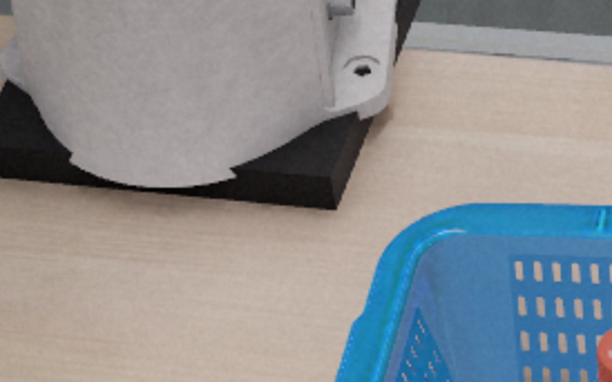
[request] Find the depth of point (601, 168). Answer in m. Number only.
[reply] 1.67
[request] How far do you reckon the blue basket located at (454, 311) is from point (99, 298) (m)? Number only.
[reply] 0.21
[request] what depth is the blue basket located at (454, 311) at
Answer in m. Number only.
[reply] 1.51
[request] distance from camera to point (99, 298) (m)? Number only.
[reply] 1.65
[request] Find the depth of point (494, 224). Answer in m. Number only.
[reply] 1.50
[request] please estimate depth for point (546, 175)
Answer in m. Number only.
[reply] 1.68
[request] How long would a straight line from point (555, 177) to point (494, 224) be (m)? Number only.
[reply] 0.18
